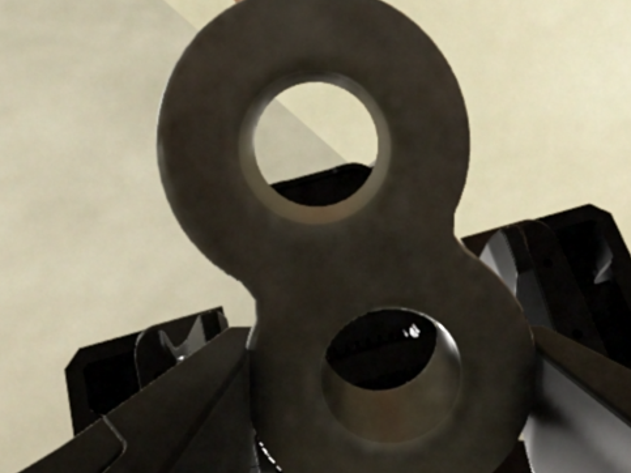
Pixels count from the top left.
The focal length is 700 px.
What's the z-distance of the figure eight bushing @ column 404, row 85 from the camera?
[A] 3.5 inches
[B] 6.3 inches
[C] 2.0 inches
A

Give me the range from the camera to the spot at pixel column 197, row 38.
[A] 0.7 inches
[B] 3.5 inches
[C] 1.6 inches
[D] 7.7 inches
B

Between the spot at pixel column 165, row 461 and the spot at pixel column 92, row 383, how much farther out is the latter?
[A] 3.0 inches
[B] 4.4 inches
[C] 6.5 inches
C

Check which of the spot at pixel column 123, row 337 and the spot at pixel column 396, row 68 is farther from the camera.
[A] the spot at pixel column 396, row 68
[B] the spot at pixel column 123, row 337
B

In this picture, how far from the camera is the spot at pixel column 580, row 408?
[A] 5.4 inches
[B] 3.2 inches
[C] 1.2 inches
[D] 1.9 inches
B

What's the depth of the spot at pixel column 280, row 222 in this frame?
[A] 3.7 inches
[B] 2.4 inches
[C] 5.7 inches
A

